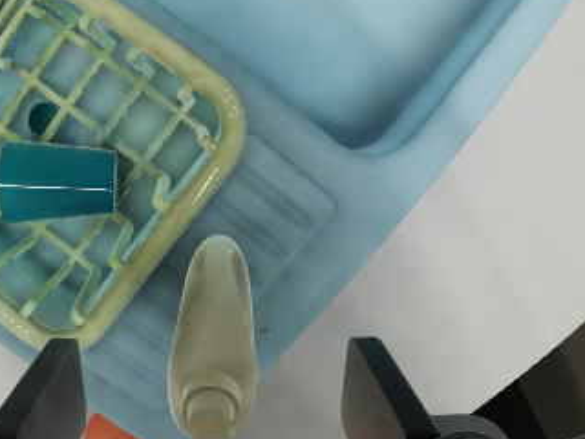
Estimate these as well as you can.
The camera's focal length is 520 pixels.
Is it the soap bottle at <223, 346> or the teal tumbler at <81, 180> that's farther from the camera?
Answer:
I'd go with the teal tumbler.
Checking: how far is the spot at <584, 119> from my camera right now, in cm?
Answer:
The camera is 32 cm from the spot at <584, 119>.
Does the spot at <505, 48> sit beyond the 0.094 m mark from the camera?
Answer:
Yep.
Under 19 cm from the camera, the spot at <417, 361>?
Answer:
Nope.
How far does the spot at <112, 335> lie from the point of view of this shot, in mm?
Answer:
Close to 210 mm.
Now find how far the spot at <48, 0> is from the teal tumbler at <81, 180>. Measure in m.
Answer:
About 0.08 m, straight-line.
